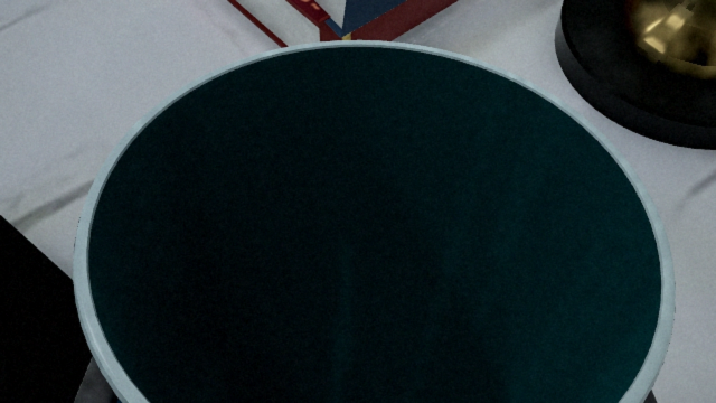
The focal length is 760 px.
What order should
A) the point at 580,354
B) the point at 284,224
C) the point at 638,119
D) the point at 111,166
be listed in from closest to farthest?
the point at 111,166 < the point at 580,354 < the point at 284,224 < the point at 638,119

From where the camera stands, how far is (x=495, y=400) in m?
0.173

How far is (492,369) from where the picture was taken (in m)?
0.171

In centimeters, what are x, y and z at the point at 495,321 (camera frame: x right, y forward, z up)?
(3.0, 16.5, -2.6)

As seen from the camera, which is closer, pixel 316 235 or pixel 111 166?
pixel 111 166

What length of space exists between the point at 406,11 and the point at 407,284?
25.6 cm

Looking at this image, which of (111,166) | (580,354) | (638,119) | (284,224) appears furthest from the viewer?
(638,119)

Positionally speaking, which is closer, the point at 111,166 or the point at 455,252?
the point at 111,166

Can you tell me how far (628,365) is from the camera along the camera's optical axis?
10.5cm

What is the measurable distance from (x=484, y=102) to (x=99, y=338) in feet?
0.256

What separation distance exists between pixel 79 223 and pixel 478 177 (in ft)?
0.249

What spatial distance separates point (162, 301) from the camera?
138mm

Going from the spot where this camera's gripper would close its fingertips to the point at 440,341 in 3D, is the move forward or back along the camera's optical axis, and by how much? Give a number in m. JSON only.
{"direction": "forward", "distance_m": 0.036}

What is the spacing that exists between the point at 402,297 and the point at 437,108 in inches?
2.23

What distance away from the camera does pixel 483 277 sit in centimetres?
16.2

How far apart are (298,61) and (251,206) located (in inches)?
1.32

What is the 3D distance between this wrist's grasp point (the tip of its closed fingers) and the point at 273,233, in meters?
0.032

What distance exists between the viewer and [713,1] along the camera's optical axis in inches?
14.21

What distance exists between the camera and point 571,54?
38.4cm

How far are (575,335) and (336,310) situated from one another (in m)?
0.068

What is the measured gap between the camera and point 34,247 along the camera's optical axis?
0.294 m

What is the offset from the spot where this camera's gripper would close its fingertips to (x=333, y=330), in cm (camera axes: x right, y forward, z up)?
(-0.7, 4.4, -0.4)

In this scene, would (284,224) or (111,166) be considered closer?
(111,166)

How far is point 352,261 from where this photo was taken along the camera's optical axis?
17.5cm

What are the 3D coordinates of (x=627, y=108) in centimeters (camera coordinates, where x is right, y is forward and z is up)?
(13.0, 36.6, 4.5)

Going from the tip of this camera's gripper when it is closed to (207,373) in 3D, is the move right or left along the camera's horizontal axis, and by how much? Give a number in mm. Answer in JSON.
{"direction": "left", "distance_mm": 34}

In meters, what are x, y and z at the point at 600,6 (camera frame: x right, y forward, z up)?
(0.128, 0.401, 0.103)
